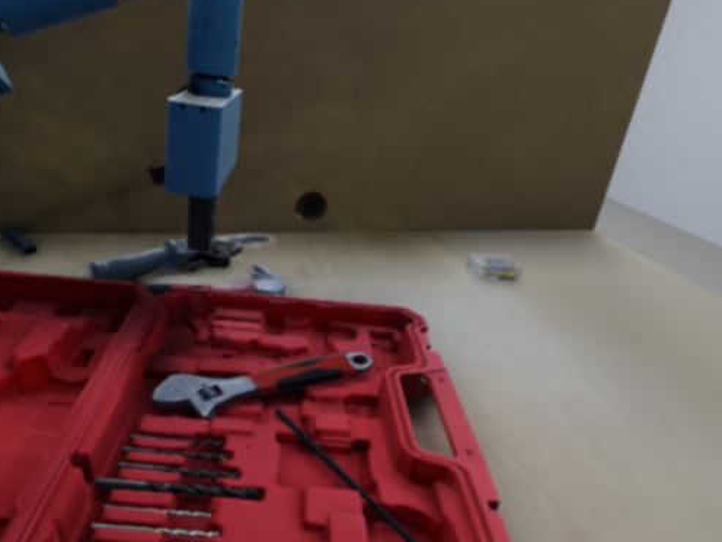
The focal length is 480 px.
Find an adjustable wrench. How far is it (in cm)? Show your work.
Position in the image: (325, 366)
Edges: (153, 402), (350, 377)
Size in the image = √((350 − 153)² + (402 − 377)²) = 199 px
Physical size ≈ 16.8 cm
Depth = focal length × physical size ÷ size in the image = 480 × 16.8 ÷ 199 = 40.5 cm
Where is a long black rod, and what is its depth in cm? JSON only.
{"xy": [377, 510], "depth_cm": 32.4}
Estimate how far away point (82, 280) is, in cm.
49.2
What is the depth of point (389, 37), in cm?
71.9
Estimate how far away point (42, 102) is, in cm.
62.5
